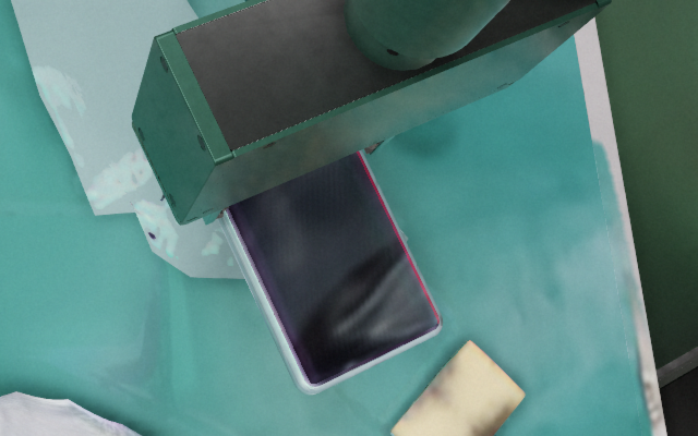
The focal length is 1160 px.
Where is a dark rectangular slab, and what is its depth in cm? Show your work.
Pixel: (354, 263)
Endpoints: (258, 306), (404, 238)
Size in pixels = sqrt((404 - 258)**2 + (306 - 238)**2) = 161 px
Real size ~ 7.6 cm
Depth = focal length * real size / size in pixels = 1160 * 7.6 / 161 = 54.8 cm
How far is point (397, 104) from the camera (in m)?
0.389
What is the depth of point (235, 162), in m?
0.355
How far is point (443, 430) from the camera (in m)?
0.600
